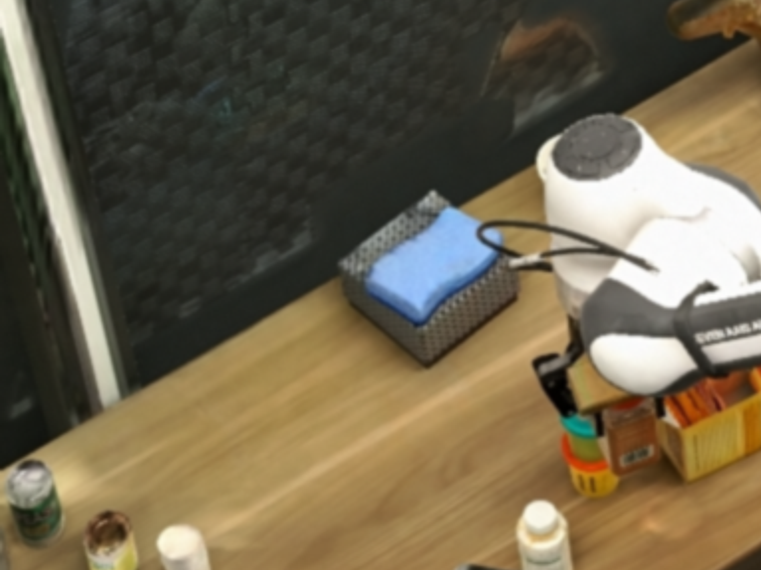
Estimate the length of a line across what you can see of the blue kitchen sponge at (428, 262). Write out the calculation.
Physical size: about 6.4 cm
Opposite edges: (408, 240), (455, 293)
Size in pixels = sqrt((455 - 408)^2 + (293 - 240)^2) = 71 px
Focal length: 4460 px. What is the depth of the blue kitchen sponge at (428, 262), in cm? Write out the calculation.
Distance from the camera = focal length * physical size / size in pixels = 4460 * 6.4 / 71 = 402.0 cm
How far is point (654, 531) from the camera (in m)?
3.762
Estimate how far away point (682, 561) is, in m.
3.743
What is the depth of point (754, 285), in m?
3.223
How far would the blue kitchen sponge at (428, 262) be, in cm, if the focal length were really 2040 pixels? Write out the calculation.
Distance from the camera = focal length * physical size / size in pixels = 2040 * 6.4 / 71 = 183.9 cm
